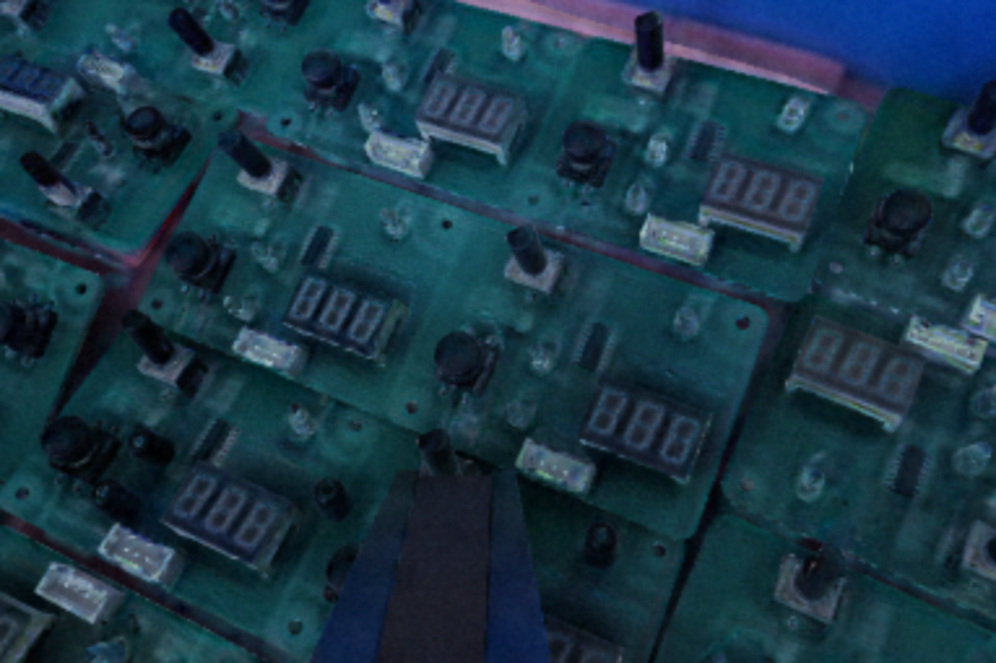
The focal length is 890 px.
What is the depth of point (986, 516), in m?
0.170
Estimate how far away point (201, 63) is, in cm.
23.2
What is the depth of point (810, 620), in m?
0.164
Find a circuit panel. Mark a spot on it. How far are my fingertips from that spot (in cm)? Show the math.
Where the fingertips would meet: pixel (455, 527), depth ≈ 16.4 cm
Circuit panel: pixel (648, 365), depth ≈ 18.7 cm
Ahead = object depth − fingertip depth = 18.7 − 16.4 = 2.3 cm
Right of the fingertips ≈ 3.9 cm
Down from the fingertips ≈ -2.8 cm
Distance = √(ahead² + right² + down²) = √(2.3² + 3.9² + (-2.8)²) = 5.3 cm
